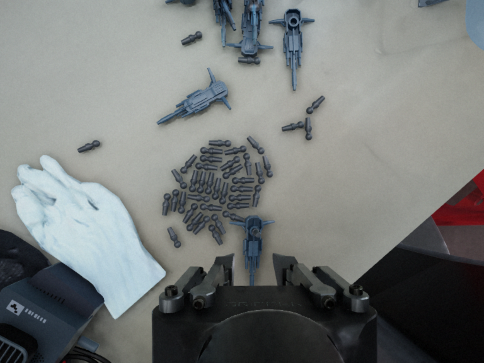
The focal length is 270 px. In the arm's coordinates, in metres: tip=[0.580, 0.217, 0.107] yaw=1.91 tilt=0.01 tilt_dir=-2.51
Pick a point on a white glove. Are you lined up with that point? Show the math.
White glove: at (52, 208)
Where the gripper would land: (252, 245)
Error right in the picture: about -0.202 m
Error up in the picture: about 0.036 m
Picture right, in the arm's axes = (cos(yaw), sin(yaw)) = (cos(1.91), sin(1.91)) = (-0.333, 0.943)
Picture up, in the arm's axes = (-sin(yaw), cos(yaw)) = (-0.943, -0.333)
Move = error right * picture right + error up * picture up = -0.202 * (-0.333, 0.943) + 0.036 * (-0.943, -0.333) = (0.033, -0.202) m
New position = tip + move = (0.580, 0.217) + (0.033, -0.202) = (0.613, 0.015) m
Distance to move = sqrt(0.033^2 + (-0.202)^2) = 0.205 m
Lined up (within 0.02 m)? 0.205 >= 0.02, so no
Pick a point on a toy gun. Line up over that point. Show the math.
Toy gun: at (253, 5)
Where the gripper would land: (252, 245)
Error right in the picture: about 0.001 m
Error up in the picture: about 0.232 m
Picture right, in the arm's axes = (cos(yaw), sin(yaw)) = (cos(1.91), sin(1.91)) = (-0.333, 0.943)
Picture up, in the arm's axes = (-sin(yaw), cos(yaw)) = (-0.943, -0.333)
Move = error right * picture right + error up * picture up = 0.001 * (-0.333, 0.943) + 0.232 * (-0.943, -0.333) = (-0.219, -0.076) m
New position = tip + move = (0.580, 0.217) + (-0.219, -0.076) = (0.361, 0.141) m
Distance to move = sqrt((-0.219)^2 + (-0.076)^2) = 0.232 m
Lined up to begin with (within 0.02 m)? 0.232 >= 0.02, so no
